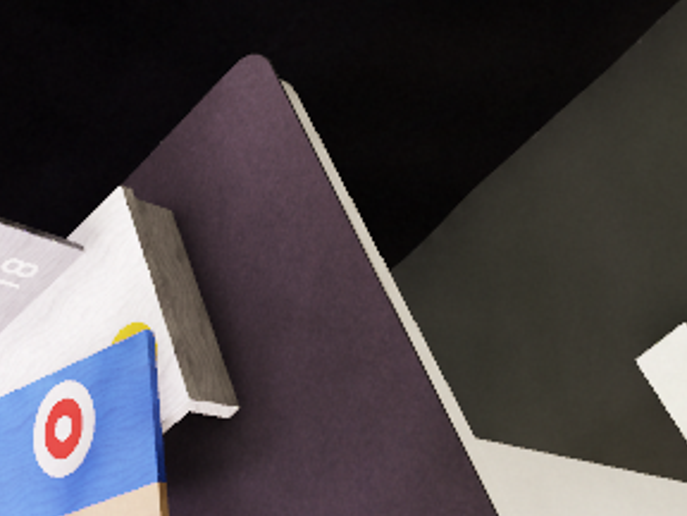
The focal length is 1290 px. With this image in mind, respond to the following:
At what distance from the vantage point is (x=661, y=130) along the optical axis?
1.520 meters

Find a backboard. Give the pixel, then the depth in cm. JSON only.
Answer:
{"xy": [51, 493], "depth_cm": 83.9}

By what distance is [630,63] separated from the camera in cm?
156.5

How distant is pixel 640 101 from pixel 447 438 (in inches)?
36.29

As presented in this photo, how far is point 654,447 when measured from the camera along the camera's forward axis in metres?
1.446

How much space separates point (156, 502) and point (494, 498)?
0.669 feet

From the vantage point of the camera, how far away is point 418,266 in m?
1.707

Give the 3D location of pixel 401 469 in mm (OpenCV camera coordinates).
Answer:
(32, 118, 736)

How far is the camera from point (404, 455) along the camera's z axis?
2.419 feet

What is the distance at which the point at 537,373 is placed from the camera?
1.559m

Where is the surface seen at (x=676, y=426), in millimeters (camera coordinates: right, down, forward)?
(360, 181, 1435)

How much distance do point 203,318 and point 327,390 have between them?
0.388 feet

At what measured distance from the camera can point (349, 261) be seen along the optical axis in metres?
0.794

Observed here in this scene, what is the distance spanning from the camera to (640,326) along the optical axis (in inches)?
58.52
